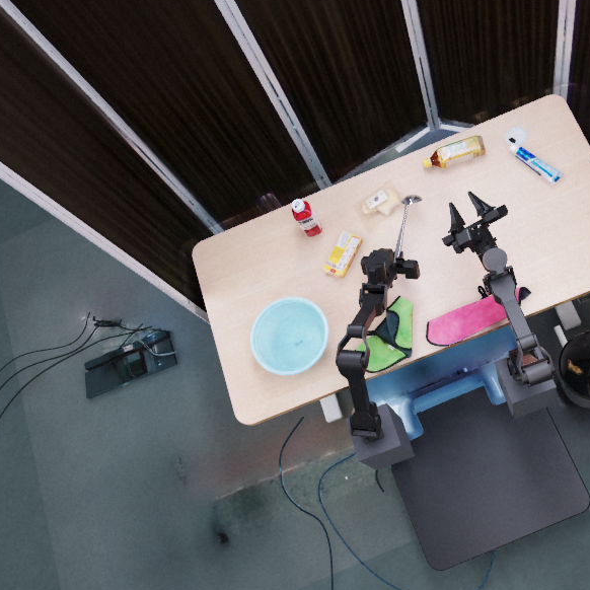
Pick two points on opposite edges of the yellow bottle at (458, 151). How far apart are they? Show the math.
True size ≈ 19.1 cm
Edge pixels: (429, 162), (484, 143)
Size in the image = √((484 - 429)² + (162 - 143)²) = 58 px
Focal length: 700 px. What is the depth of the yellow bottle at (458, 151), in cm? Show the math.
Distance from the camera = focal length × true size / size in the image = 700 × 19.1 / 58 = 230.5 cm
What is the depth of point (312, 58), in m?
2.445
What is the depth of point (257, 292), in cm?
238.4
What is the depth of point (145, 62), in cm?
214.9
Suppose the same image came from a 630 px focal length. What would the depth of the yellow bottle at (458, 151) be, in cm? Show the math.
Distance from the camera = focal length × true size / size in the image = 630 × 19.1 / 58 = 207.5 cm
